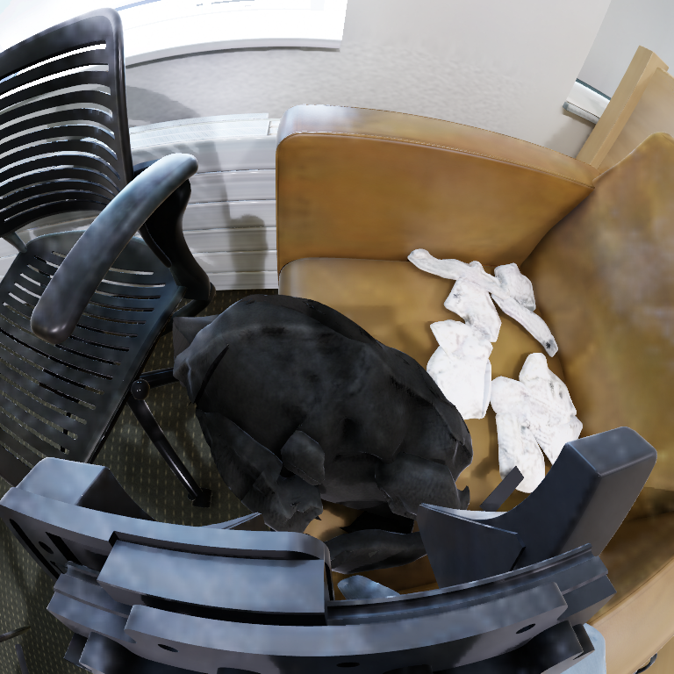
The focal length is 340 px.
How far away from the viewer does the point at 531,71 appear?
47.2 centimetres

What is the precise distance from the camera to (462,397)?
1.387ft

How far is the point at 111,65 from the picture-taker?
0.669 ft

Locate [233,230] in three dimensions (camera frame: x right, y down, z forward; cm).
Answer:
(-22.9, -23.4, 68.9)

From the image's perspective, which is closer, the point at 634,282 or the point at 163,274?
the point at 634,282

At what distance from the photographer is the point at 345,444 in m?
0.300

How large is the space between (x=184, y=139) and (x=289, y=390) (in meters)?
0.502

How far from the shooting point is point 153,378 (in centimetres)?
73.4

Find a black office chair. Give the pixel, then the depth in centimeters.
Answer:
(165,253), 39.8 centimeters

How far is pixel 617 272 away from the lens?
1.310 feet

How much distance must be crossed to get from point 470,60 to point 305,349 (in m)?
0.656

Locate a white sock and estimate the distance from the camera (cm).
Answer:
[425, 259], 59.2 cm

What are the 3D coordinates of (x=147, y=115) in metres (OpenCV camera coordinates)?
(-0.397, -0.465, 0.519)

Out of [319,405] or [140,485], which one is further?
[140,485]

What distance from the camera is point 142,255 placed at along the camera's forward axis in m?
0.525

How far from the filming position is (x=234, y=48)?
0.436 meters

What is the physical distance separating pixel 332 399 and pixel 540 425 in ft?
1.115

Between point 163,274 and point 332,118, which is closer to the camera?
point 332,118

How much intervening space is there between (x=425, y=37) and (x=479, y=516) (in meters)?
0.721
